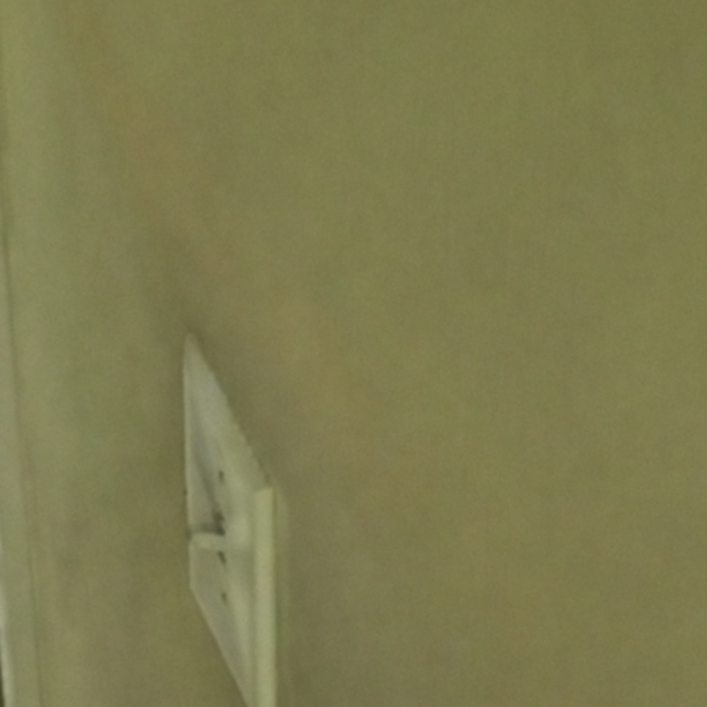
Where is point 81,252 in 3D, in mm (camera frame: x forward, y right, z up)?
(1270, -106, 39)

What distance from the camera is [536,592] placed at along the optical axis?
83.4 cm

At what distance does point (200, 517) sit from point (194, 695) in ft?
0.44

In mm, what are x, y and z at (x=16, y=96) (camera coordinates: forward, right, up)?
(1317, -136, 104)

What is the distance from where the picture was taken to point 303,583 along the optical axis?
106.2 cm

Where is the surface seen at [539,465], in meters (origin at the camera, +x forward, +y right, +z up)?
(0.807, 0.046, -0.028)

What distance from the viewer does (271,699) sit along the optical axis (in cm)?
113.7

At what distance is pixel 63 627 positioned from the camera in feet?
4.95

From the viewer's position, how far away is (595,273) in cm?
73.8

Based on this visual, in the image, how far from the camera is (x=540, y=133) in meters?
0.75

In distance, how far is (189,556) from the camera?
119.0cm

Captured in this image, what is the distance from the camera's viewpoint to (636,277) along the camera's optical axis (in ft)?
2.34

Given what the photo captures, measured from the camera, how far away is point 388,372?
2.995 feet
